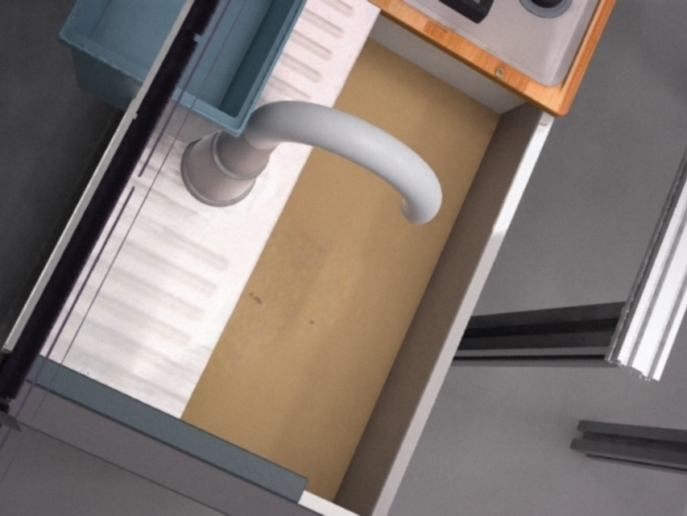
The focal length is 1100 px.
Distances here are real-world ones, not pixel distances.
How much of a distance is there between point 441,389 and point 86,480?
0.434m

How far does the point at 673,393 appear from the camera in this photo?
144.8 centimetres

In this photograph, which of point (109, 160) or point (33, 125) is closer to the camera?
point (109, 160)

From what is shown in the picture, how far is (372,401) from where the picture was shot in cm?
86.3

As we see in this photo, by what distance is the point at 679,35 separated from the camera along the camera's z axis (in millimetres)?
1502

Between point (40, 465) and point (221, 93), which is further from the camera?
point (40, 465)

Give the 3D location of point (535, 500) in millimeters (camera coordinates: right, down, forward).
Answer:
(241, 303, 1373)

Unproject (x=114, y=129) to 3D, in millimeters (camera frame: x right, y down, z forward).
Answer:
(-261, -146, 1254)

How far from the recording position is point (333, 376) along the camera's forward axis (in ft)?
2.805

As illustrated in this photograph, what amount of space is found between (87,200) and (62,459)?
0.788 meters

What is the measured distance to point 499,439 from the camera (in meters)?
1.365

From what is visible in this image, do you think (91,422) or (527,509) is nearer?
(91,422)

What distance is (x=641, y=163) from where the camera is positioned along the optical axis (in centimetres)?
146.5

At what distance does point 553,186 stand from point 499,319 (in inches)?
16.57

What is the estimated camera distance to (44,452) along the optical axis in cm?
119.9

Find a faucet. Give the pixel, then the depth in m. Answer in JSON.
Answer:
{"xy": [217, 165], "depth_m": 0.669}

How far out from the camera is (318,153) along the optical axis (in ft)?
2.847

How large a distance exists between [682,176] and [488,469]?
1.958 ft
